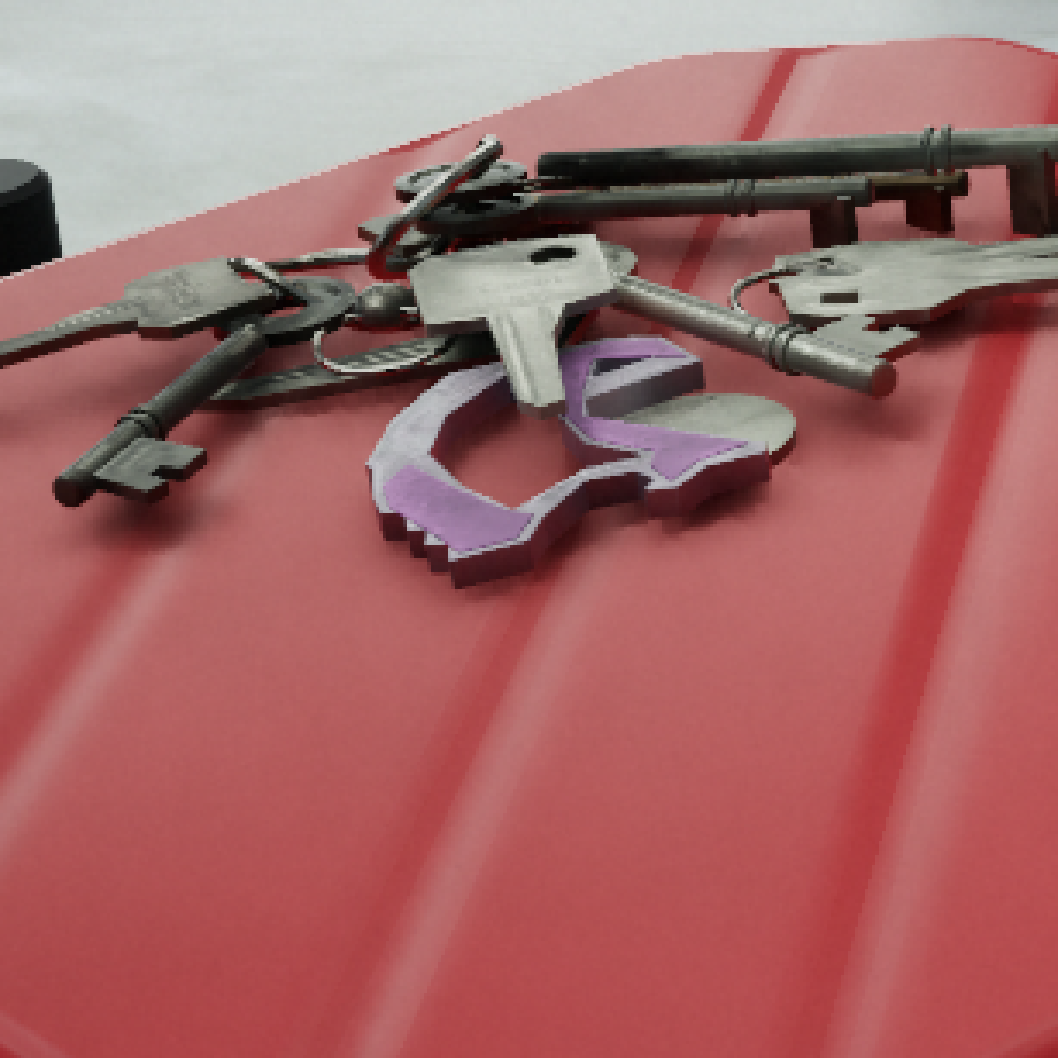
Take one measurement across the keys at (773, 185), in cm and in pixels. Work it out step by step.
Real size ≈ 8.9 cm
Opposite edges: (399, 211), (1054, 166)
Apparent size = sqrt((1054 - 399)^2 + (211 - 166)^2) = 657 px
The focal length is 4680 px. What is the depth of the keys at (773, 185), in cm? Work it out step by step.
Distance = focal length * real size / apparent size = 4680 * 8.9 / 657 = 63.4 cm
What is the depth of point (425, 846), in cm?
49.4
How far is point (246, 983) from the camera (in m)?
0.469
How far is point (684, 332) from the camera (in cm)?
60.7
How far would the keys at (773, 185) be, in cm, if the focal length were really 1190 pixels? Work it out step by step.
Distance = focal length * real size / apparent size = 1190 * 8.9 / 657 = 16.1 cm
